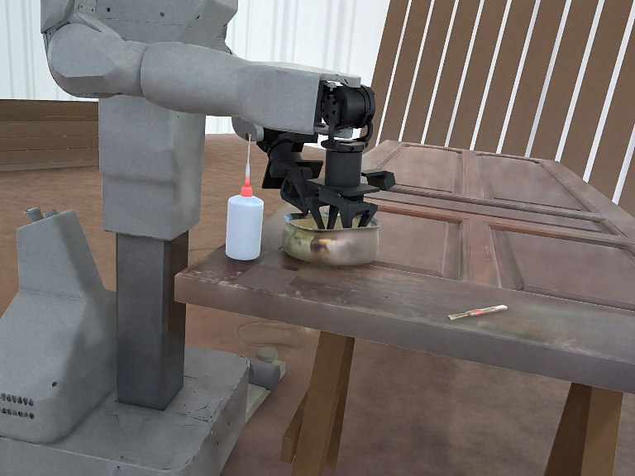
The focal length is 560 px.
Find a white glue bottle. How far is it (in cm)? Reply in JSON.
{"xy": [241, 235], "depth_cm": 82.4}
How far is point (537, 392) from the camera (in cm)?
201.0
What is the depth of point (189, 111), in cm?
87.2
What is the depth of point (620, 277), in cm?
96.7
